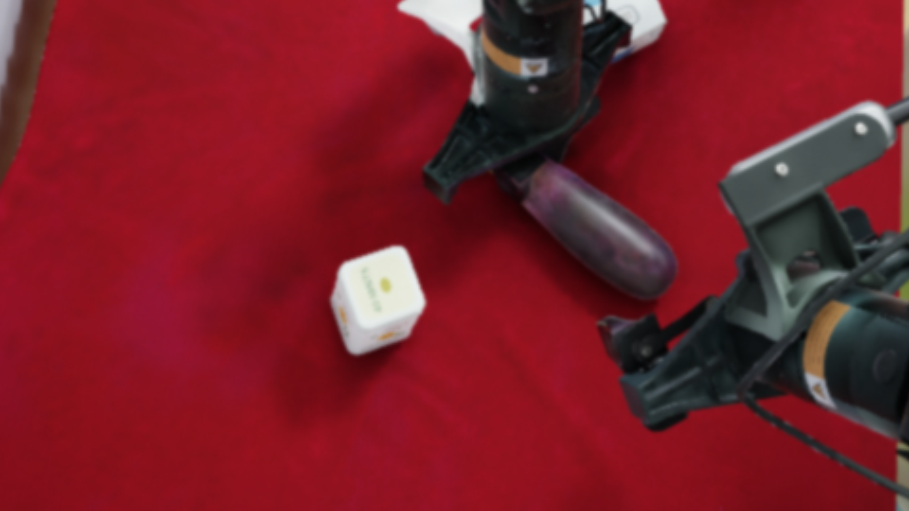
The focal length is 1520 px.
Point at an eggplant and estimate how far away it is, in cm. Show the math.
Pixel: (584, 233)
Edges: (577, 257), (616, 202)
Apparent span = √((616 - 577)² + (257 - 202)²) = 67 px
Real span ≈ 4.2 cm
Distance from the camera = focal length · real span / apparent span = 1520 · 4.2 / 67 = 95.3 cm
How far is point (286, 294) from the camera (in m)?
0.950
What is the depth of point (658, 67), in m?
1.044
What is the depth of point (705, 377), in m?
0.712
